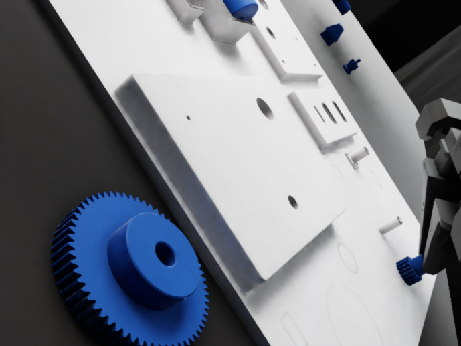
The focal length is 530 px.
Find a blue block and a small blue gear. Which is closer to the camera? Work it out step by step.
Blue block: pixel (332, 35), depth ~ 66.9 cm
Small blue gear: pixel (406, 270), depth ~ 42.6 cm
Compare the depths: 42.6 < 66.9
Closer to the camera: small blue gear
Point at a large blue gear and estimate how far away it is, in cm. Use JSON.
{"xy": [144, 272], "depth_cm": 16.9}
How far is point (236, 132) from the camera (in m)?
0.28
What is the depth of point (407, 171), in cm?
68.8
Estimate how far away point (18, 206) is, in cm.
16.9
